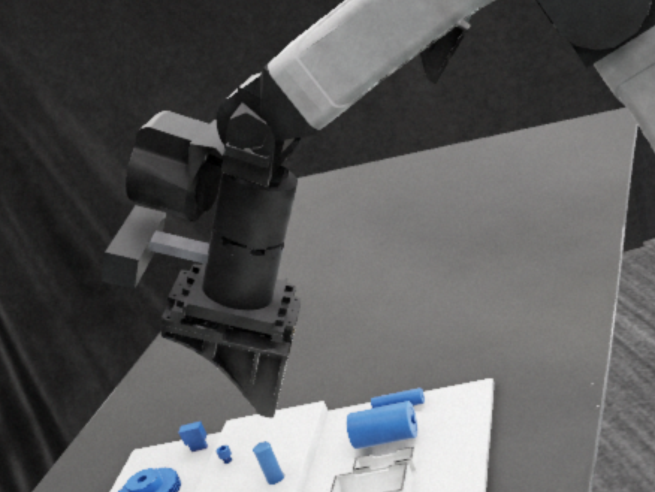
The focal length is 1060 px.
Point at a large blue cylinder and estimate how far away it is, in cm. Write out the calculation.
Pixel: (391, 417)
Opposite edges: (346, 432), (416, 418)
Span in the image = √((416 - 346)² + (432 - 418)²) = 71 px
Real span ≈ 6.4 cm
Distance from the camera = focal length × real span / span in the image = 1060 × 6.4 / 71 = 95.5 cm
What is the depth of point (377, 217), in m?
1.49
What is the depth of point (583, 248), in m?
1.21
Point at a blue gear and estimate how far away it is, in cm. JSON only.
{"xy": [153, 483], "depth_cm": 98.9}
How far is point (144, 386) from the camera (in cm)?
124.2
